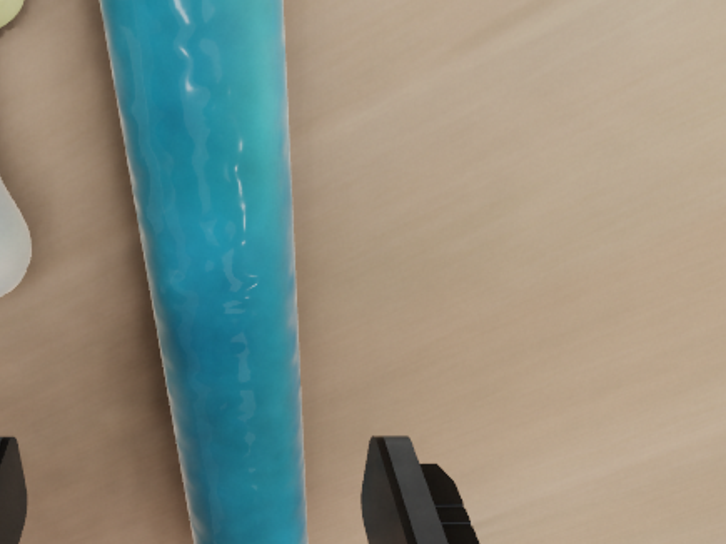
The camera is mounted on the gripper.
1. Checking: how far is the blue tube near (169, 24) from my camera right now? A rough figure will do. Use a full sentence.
The distance between the lens and the blue tube near (169, 24) is 16 cm.
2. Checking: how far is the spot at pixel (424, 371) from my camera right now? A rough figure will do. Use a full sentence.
The distance between the lens and the spot at pixel (424, 371) is 28 cm.
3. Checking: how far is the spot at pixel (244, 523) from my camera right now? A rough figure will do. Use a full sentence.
The distance between the lens and the spot at pixel (244, 523) is 24 cm.
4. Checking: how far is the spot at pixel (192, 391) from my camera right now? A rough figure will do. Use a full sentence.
The distance between the lens and the spot at pixel (192, 391) is 21 cm.
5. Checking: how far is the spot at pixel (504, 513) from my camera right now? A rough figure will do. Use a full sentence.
The distance between the lens and the spot at pixel (504, 513) is 32 cm.
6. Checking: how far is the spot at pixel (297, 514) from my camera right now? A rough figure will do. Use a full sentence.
The distance between the lens and the spot at pixel (297, 514) is 26 cm.
